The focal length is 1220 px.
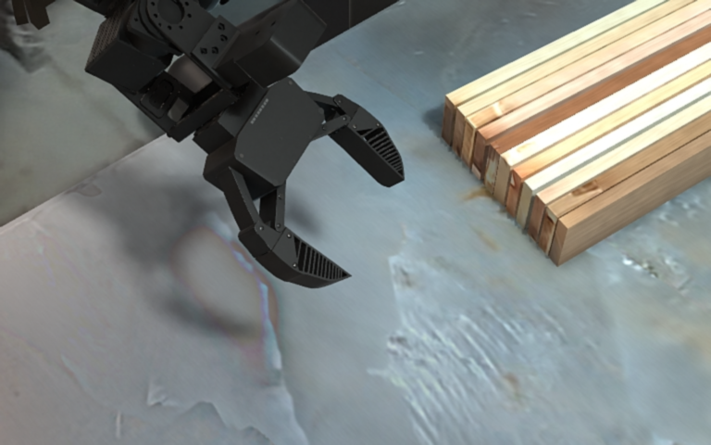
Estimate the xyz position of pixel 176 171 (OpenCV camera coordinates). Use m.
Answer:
(-0.168, -0.047, 1.144)

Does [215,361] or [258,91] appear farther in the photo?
[215,361]

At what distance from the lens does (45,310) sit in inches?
41.73

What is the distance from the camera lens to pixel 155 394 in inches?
39.98

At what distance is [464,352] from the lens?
1.04m

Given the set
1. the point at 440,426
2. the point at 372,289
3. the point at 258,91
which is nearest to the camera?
the point at 258,91

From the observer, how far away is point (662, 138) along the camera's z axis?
109.4 centimetres

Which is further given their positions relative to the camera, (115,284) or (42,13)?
(42,13)

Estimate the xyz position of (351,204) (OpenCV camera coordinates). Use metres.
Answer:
(-0.004, -0.017, 1.125)

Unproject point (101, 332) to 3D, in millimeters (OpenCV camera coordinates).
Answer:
(-219, 94, 1048)

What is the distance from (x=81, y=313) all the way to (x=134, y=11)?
1.123ft

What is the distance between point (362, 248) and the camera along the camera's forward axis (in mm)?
1097

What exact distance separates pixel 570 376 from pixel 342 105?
1.021ft

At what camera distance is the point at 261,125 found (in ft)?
2.81

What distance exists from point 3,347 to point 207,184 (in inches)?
9.33

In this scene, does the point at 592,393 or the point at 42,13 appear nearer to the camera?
the point at 592,393

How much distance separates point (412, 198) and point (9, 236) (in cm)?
36.8

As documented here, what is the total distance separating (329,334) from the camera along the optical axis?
3.440 ft

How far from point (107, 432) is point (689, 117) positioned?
0.58 meters

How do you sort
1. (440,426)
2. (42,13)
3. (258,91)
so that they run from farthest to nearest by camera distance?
(42,13) > (440,426) > (258,91)

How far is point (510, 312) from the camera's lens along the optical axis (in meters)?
1.06

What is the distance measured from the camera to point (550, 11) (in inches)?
49.68

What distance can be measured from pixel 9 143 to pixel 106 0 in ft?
3.90
